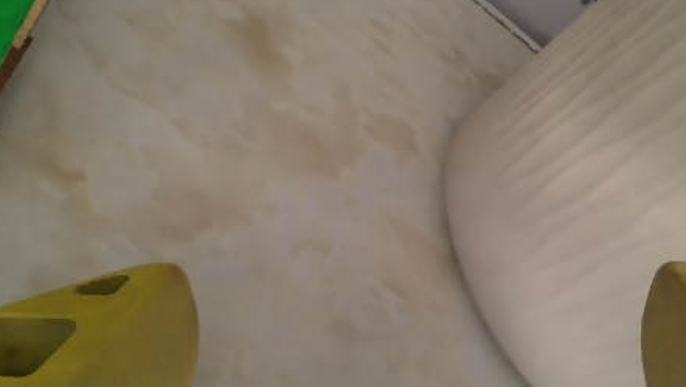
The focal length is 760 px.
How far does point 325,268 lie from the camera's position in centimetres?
32.2

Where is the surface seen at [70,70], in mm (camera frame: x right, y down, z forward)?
(-101, -46, 293)

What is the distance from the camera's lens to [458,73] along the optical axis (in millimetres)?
469

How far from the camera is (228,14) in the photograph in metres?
0.36

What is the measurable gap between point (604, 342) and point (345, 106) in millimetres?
167

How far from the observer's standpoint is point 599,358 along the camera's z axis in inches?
13.01

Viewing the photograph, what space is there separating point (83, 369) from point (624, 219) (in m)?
0.27

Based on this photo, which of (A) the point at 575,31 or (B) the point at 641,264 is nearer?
(B) the point at 641,264

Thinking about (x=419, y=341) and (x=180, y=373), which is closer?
(x=180, y=373)

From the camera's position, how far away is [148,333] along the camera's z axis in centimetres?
8.6

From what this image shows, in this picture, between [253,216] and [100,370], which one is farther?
[253,216]

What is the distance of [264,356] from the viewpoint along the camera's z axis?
11.11 inches

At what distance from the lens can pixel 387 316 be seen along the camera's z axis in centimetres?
33.0

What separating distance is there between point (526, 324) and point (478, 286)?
0.097 ft

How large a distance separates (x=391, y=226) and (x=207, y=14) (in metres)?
0.13

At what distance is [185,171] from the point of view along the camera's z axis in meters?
0.30

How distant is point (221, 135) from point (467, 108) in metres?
0.18

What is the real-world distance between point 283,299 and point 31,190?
0.323 ft

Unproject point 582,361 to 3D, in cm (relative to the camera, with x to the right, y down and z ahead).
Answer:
(10.8, 7.6, 33.6)

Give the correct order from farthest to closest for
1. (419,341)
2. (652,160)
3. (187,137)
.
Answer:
(419,341) → (187,137) → (652,160)

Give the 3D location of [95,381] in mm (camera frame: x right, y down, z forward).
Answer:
(-24, 18, 75)

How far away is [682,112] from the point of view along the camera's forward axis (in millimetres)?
281

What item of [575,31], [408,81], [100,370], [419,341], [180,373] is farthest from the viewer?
[408,81]
